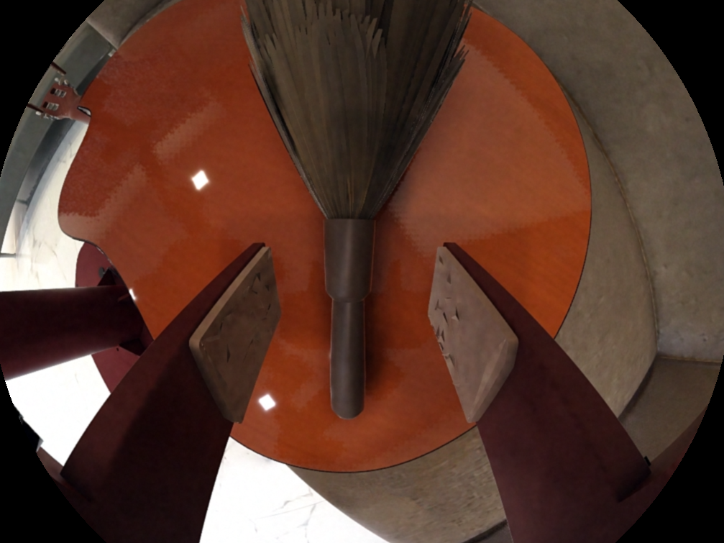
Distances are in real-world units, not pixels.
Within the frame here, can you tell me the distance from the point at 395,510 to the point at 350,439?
10.22 inches

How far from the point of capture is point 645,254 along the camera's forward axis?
23.3cm

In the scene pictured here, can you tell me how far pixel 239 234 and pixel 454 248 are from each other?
0.315 feet

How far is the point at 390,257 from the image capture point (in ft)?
0.369

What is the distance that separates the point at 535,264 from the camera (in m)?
0.115

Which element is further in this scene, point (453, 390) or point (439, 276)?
point (453, 390)

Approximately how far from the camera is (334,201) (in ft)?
0.262

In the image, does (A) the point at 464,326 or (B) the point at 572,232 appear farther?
(B) the point at 572,232

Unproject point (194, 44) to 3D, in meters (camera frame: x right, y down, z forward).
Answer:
(-0.130, -0.177, 0.112)

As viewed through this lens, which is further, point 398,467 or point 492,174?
point 398,467

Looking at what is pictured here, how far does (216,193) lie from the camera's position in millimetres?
111

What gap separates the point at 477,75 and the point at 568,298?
146 mm

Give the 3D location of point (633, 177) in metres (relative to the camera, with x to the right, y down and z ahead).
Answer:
(0.396, -0.137, 0.204)

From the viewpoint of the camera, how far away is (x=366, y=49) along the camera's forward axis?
0.050 meters

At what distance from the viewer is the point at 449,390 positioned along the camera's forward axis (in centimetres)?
11.3

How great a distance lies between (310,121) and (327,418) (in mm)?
126

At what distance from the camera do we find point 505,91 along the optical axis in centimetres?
11.6

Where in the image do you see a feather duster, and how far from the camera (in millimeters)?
(382, 103), 62 millimeters
